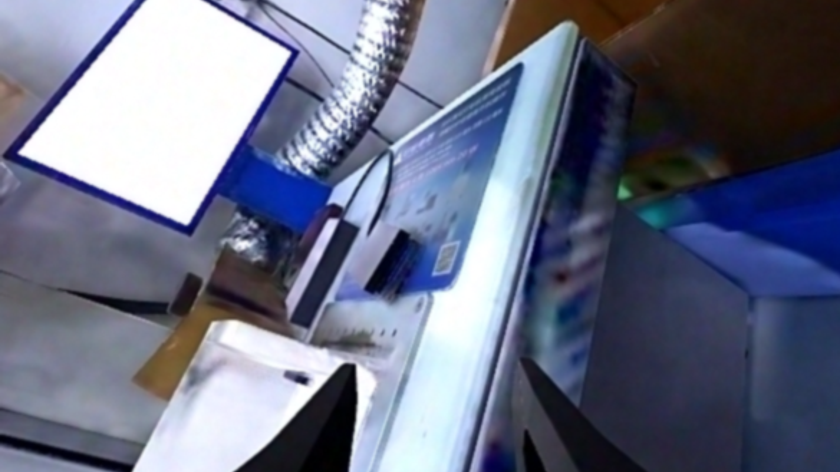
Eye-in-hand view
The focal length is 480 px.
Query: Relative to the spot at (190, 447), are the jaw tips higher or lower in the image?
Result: Higher
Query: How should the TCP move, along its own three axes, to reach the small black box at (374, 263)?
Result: Left 2.7 inches, down 6.5 inches, forward 12.4 inches
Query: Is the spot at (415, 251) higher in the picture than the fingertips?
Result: Yep
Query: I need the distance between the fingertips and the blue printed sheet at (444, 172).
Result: Roughly 16.3 inches
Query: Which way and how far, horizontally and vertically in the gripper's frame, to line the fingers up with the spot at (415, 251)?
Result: Left 1.1 inches, down 6.1 inches
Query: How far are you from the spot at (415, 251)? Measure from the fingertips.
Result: Roughly 14.0 inches
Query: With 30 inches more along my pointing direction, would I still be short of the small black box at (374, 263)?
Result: Nope
